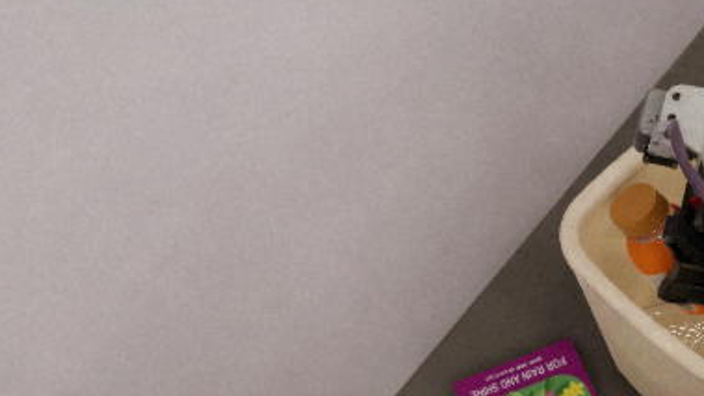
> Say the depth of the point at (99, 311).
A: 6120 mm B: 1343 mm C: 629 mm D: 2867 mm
C
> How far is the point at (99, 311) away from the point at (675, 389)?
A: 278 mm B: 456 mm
B
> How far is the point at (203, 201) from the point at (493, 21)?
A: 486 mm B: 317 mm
B
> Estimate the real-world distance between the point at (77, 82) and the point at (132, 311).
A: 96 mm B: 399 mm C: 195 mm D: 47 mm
C
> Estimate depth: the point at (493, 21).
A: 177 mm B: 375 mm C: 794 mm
C
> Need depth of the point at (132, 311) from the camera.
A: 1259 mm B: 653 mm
B
